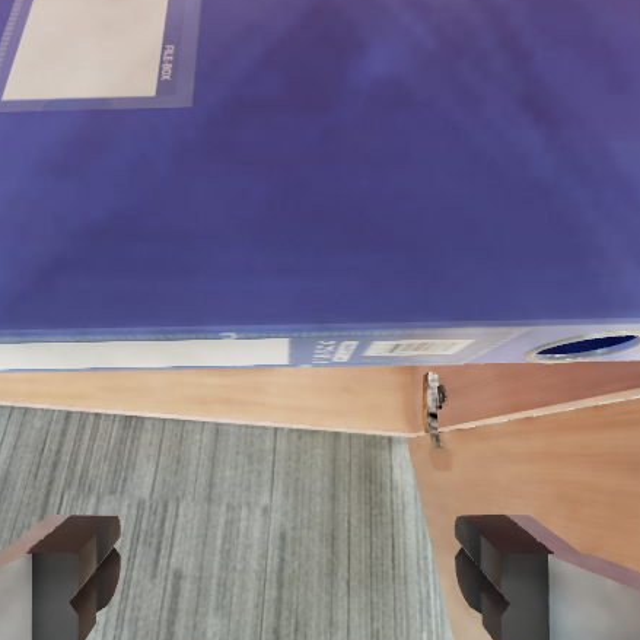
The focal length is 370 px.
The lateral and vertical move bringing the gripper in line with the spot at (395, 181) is 2.9 centimetres right and 8.9 centimetres up.
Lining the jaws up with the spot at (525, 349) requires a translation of 6.8 centimetres right and 4.4 centimetres up.
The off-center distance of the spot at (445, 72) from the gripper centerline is 4.8 centimetres right.
